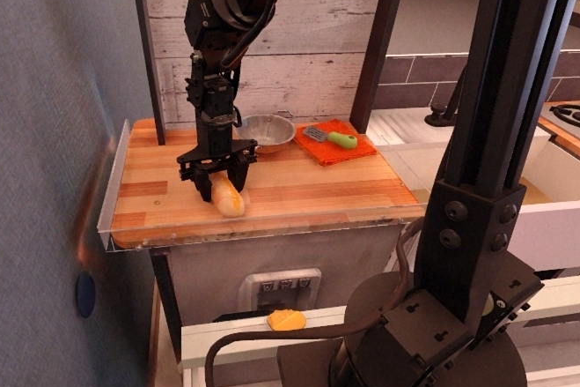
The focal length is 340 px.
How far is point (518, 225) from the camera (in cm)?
46.9
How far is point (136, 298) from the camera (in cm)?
68.3
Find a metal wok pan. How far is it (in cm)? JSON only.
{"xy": [252, 128], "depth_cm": 56.4}
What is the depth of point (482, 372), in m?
0.19
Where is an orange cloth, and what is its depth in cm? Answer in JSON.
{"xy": [328, 155], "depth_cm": 51.6}
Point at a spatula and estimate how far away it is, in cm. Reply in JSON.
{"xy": [351, 144], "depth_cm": 51.8}
